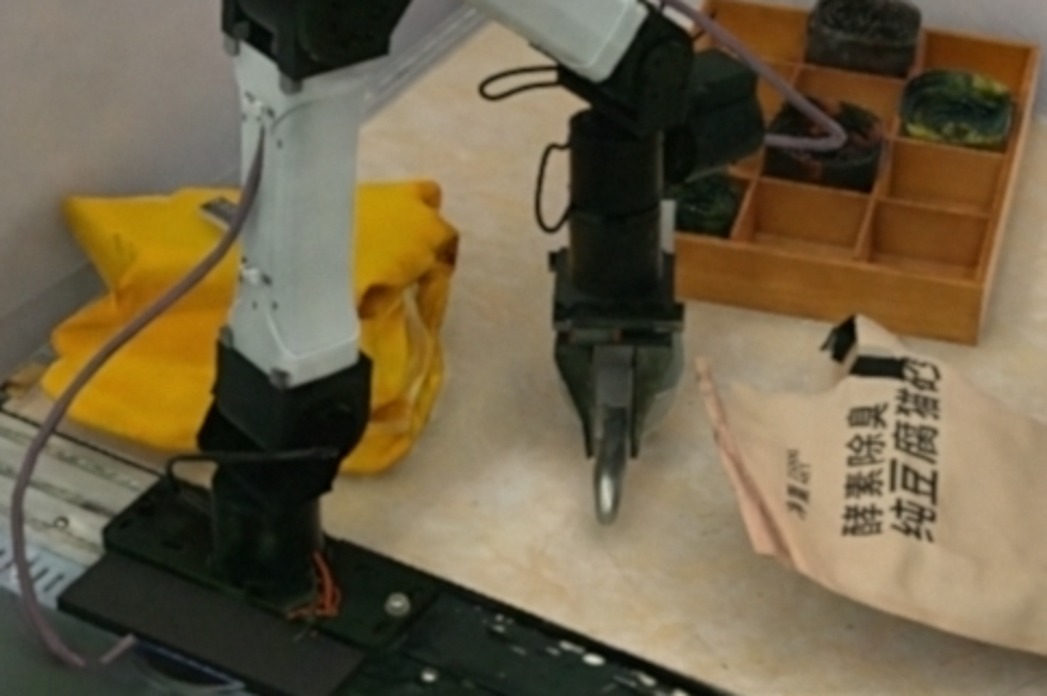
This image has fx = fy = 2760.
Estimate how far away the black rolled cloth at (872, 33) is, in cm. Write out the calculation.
True span: about 8.7 cm
Endpoints: (807, 22), (918, 41)
Apparent span = sqrt((918 - 807)^2 + (41 - 22)^2) = 113 px
Distance = focal length * true span / apparent span = 2760 * 8.7 / 113 = 212.5 cm
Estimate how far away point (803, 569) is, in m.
1.517
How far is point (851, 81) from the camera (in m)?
2.083
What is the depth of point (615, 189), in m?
1.656
